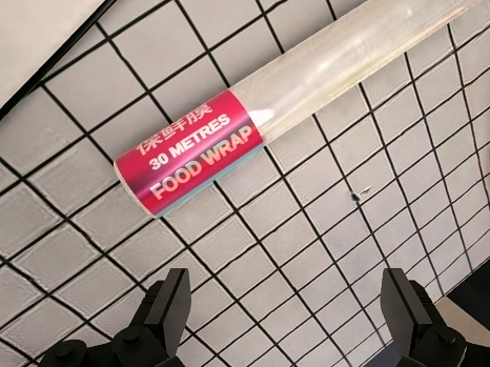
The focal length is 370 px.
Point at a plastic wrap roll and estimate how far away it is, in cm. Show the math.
Location: (341, 48)
Opposite edges: (294, 47), (329, 102)
Apparent size = √((329 − 294)² + (102 − 47)²) = 65 px
Actual size ≈ 4.4 cm
Depth = focal length × actual size / apparent size = 370 × 4.4 / 65 = 25.0 cm
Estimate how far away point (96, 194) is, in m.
0.256
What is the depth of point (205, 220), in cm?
29.7
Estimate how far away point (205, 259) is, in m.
0.310
